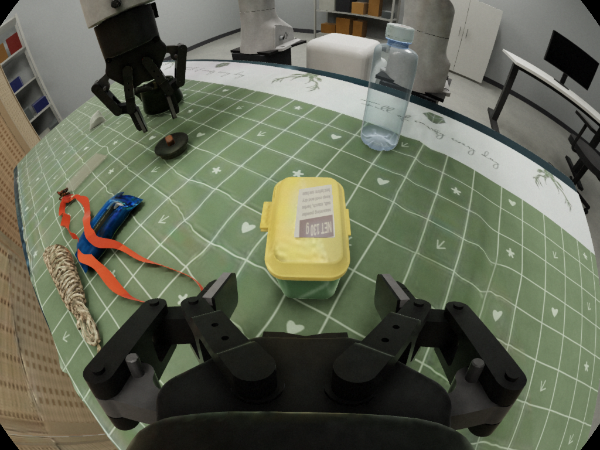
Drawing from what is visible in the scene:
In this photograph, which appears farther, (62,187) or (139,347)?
(62,187)

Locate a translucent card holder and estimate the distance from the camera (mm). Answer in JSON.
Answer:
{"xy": [75, 181], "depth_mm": 321}

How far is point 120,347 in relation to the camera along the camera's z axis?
6.2 centimetres

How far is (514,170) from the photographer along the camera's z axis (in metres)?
0.316

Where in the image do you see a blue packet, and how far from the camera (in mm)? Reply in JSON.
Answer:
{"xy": [102, 220], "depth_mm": 240}

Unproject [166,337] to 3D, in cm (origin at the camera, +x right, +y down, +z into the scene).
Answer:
(-6.1, 5.1, 9.3)

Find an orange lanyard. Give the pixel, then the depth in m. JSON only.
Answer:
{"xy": [88, 232], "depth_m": 0.225}

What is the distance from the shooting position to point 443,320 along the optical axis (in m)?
0.091

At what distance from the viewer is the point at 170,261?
0.772ft

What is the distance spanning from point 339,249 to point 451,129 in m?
0.385

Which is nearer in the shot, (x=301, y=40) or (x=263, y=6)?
(x=263, y=6)

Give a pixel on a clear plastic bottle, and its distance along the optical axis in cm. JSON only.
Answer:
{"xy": [396, 75], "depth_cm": 22.8}

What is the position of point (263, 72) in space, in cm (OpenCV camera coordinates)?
(-8.7, -37.0, 51.9)

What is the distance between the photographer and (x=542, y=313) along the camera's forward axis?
0.587 feet

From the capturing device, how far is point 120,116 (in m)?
0.455

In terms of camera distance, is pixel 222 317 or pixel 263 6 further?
pixel 263 6

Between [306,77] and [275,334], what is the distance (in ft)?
1.800

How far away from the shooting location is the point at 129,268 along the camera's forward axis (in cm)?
22.9

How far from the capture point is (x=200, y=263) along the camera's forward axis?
0.234m

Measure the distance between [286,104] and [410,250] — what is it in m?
0.329

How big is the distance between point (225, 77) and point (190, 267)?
50.2 cm

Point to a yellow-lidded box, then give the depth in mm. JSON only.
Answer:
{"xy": [313, 203], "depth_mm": 181}

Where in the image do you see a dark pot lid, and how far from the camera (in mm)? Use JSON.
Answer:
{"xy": [165, 152], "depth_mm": 320}
